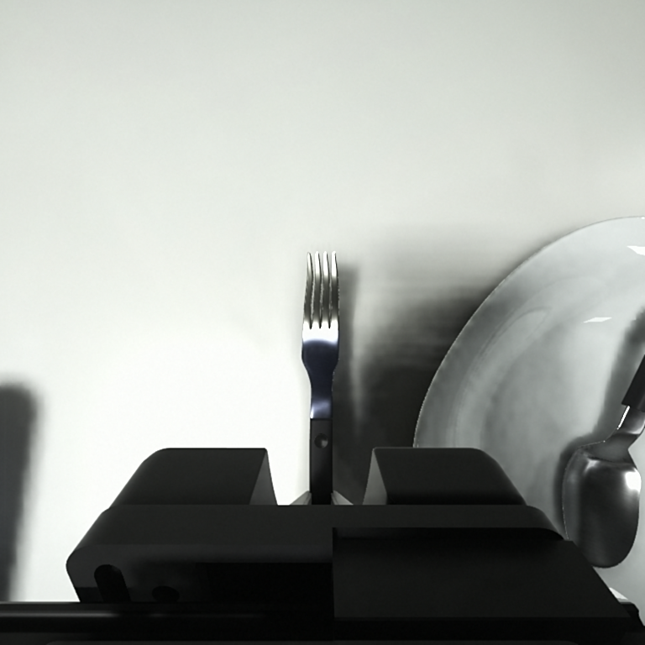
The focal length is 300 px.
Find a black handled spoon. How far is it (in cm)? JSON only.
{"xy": [605, 495], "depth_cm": 15.7}
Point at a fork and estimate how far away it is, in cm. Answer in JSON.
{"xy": [321, 479], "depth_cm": 13.9}
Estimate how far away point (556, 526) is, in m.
0.157
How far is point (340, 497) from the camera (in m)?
0.124
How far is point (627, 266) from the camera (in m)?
0.153
